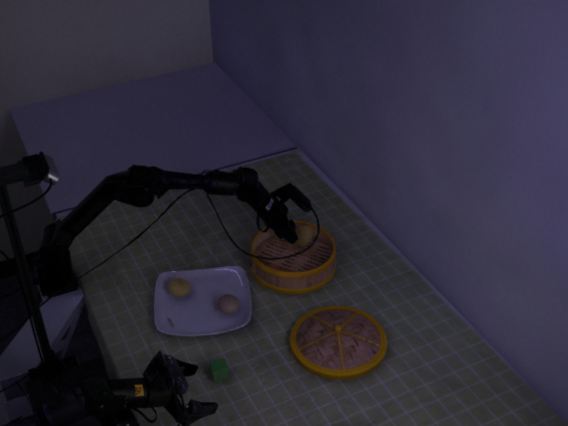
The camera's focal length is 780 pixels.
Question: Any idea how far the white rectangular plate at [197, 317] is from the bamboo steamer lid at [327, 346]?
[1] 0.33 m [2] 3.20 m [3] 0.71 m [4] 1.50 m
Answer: 1

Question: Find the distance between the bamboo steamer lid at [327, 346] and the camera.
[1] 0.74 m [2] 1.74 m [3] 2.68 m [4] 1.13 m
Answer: 2

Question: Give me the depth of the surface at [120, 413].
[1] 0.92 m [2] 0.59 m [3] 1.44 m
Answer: 3

